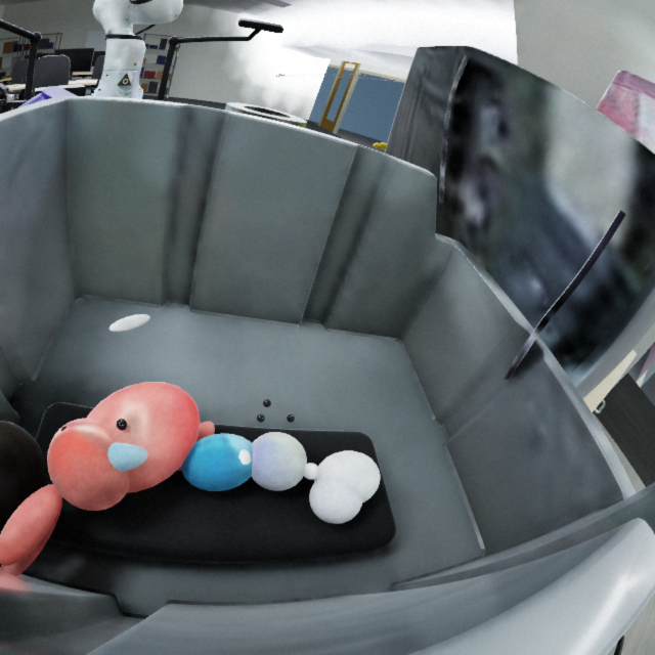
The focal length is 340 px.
From the lens, the white lumpy toy at <330, 490> is about 5 inches away.
The additional distance from the camera to the surface at <617, 108>, beyond the surface at <362, 398>, is 6 inches.
The distance from the camera to the coral-red plush animal at <153, 442> is 4 inches.
The surface at <532, 151> has a depth from the camera of 8 inches.
The surface at <511, 82> has a depth from the camera of 7 inches.
From the lens, the surface at <601, 331> is about 8 inches away.
